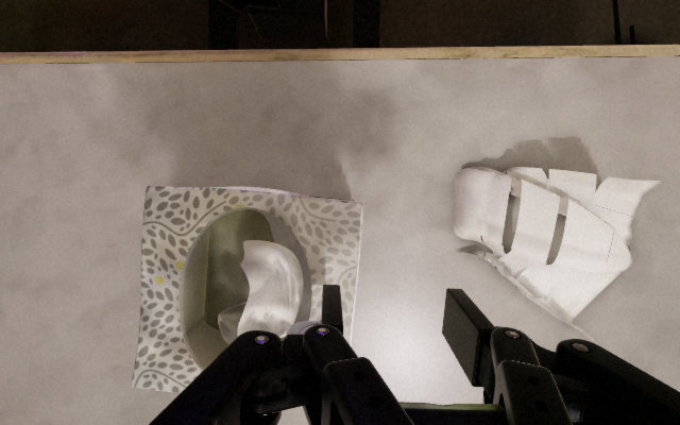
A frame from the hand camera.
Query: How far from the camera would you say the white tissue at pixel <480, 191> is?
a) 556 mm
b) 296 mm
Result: b
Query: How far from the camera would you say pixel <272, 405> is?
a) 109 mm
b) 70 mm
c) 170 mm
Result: a
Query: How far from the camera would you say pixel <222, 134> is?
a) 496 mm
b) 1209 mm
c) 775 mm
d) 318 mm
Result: d
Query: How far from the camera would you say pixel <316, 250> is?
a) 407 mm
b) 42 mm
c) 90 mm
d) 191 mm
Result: d
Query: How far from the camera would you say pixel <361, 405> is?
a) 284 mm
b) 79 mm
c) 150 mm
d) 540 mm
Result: b
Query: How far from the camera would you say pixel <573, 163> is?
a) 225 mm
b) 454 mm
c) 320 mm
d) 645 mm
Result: c
